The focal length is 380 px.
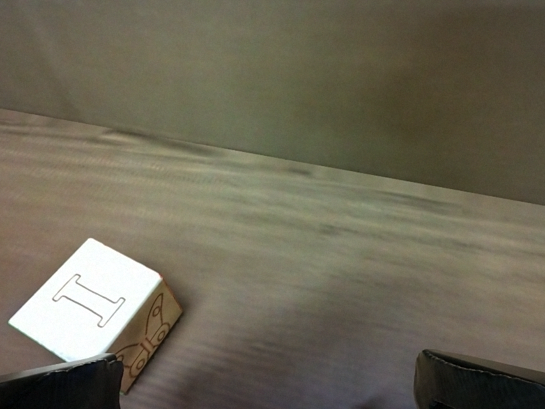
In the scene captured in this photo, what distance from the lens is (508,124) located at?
0.139 meters

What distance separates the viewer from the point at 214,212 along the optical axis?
0.164m

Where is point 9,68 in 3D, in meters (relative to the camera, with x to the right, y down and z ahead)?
(-0.126, -0.065, 0.189)

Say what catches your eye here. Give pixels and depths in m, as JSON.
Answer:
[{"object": "wooden alphabet block", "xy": [114, 310], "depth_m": 0.107}]

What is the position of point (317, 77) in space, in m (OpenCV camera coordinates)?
(0.017, -0.049, 0.145)

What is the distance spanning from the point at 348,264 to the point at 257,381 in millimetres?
54

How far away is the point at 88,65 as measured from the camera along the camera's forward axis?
0.567ft

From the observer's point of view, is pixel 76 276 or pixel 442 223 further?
pixel 442 223

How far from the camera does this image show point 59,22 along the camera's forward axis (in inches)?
6.24

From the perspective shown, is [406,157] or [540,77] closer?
[540,77]

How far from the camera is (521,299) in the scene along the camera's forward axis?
0.137 meters

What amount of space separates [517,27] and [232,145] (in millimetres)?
123

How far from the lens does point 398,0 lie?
116 millimetres

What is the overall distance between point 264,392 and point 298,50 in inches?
4.62

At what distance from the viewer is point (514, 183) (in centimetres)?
16.0

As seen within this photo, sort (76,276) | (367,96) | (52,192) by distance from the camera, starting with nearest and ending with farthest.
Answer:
(76,276)
(367,96)
(52,192)

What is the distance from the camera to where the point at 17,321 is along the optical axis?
107 mm

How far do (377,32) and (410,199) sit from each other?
73mm
